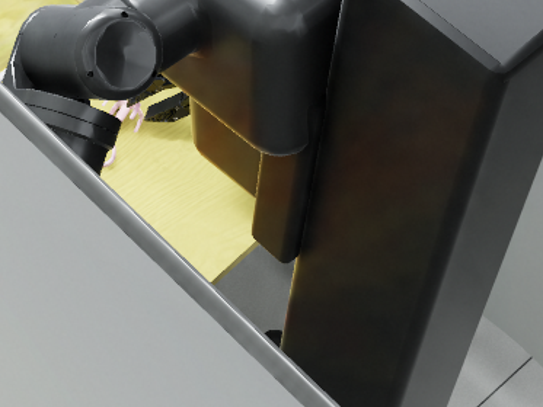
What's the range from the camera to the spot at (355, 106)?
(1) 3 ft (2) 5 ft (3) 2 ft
(2) 5 ft
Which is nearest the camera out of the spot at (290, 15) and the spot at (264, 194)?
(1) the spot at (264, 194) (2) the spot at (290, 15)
(2) the spot at (290, 15)
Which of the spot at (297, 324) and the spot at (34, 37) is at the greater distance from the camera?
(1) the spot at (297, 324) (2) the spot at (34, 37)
(1) the spot at (297, 324)
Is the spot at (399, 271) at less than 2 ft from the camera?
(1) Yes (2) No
(2) No
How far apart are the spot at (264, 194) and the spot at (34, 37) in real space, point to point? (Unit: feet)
1 ft.
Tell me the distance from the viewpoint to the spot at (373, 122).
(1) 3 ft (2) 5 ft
(2) 5 ft
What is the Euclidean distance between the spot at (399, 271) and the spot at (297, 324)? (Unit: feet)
1 ft.
